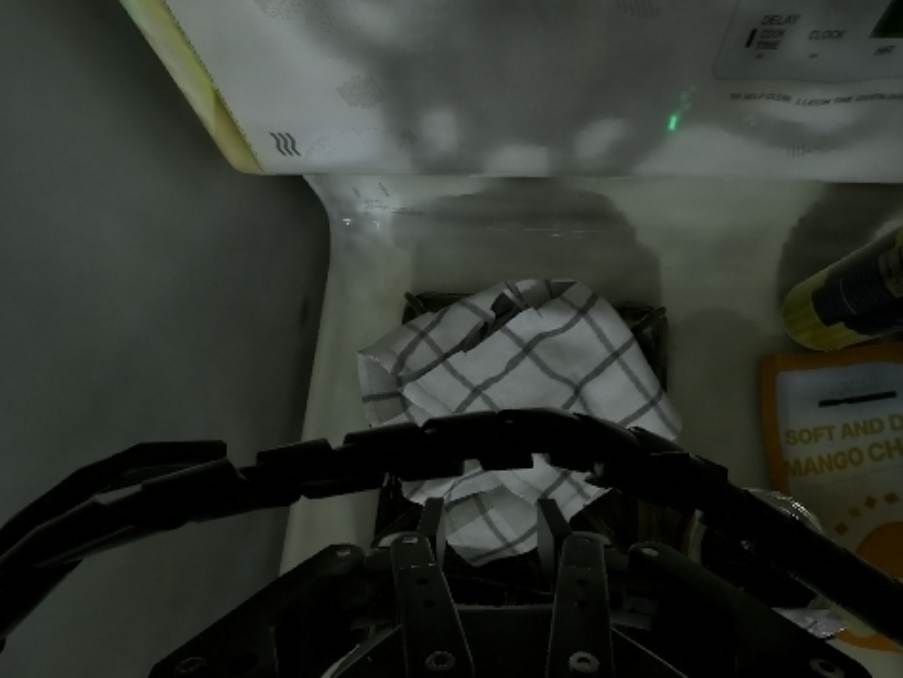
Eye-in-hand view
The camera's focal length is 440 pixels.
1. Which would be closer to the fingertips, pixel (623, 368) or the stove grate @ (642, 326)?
pixel (623, 368)
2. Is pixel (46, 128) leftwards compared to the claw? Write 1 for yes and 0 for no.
1
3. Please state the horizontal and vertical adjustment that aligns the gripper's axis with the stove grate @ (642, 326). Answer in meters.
right by 0.116 / up by 0.079
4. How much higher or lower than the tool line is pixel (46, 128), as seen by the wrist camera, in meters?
up by 0.164
